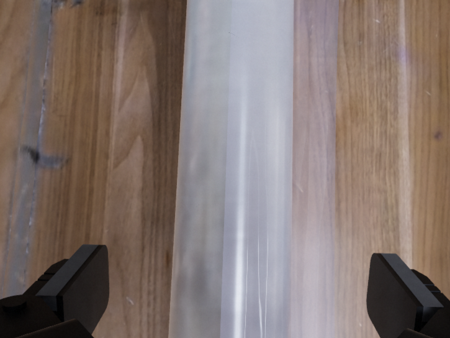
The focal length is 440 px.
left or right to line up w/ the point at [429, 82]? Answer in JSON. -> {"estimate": "right"}
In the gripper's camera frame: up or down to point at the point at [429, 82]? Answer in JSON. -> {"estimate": "up"}
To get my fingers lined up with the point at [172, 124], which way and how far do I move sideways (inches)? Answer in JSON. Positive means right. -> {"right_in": -2.5}
